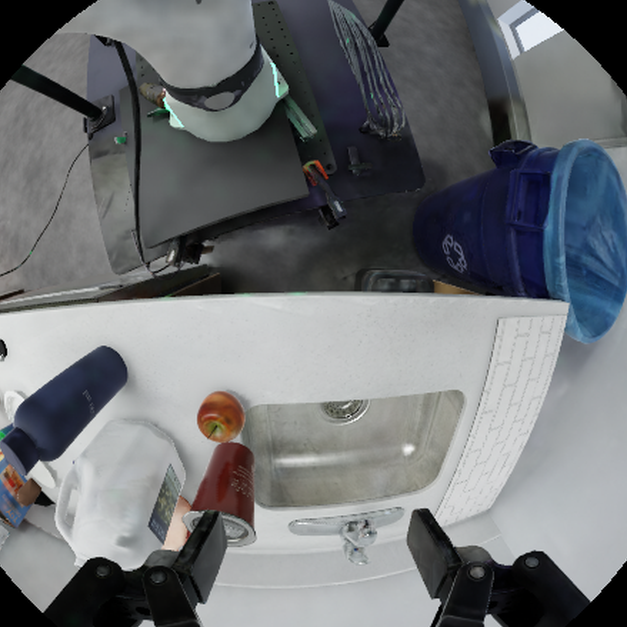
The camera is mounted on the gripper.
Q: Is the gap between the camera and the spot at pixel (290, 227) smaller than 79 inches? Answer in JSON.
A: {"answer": true}
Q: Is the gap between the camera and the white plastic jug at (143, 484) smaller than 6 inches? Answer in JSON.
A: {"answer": false}
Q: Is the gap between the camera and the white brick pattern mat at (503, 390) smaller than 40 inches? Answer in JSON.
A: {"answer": true}
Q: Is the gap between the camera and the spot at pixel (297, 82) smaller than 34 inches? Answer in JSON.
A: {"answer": true}
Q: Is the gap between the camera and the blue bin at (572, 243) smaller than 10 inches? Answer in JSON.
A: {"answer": false}
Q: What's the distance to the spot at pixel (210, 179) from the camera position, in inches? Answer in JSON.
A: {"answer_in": 13.4}
